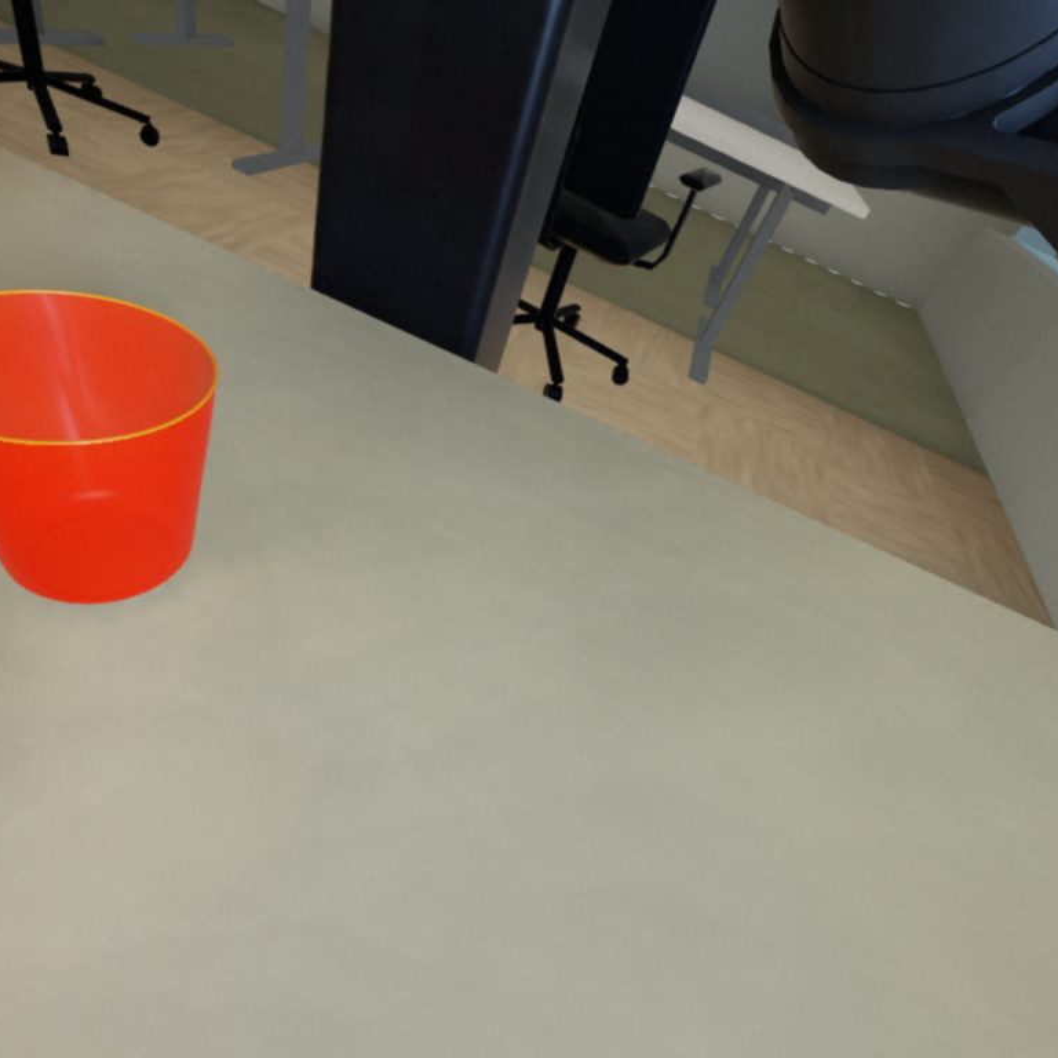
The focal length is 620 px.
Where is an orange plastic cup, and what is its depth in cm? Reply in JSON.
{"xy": [35, 422], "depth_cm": 21.7}
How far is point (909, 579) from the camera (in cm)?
42.1
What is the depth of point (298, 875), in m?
0.183
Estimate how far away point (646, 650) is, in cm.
29.3
